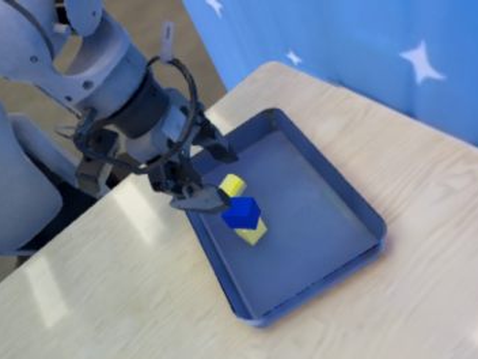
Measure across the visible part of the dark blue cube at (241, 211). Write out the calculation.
Physical size ≈ 3.7 cm
Edge pixels: (241, 197), (241, 228)
Size in the image = 228 − 197 = 31 px
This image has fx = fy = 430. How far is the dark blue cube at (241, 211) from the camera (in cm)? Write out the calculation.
Distance from the camera = focal length × physical size ÷ size in the image = 430 × 3.7 ÷ 31 = 51.3 cm
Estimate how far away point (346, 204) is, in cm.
52.3
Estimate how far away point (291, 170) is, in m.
0.589
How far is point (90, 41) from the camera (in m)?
0.380
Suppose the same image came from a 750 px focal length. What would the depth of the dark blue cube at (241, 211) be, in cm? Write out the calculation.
Distance from the camera = focal length × physical size ÷ size in the image = 750 × 3.7 ÷ 31 = 89.5 cm
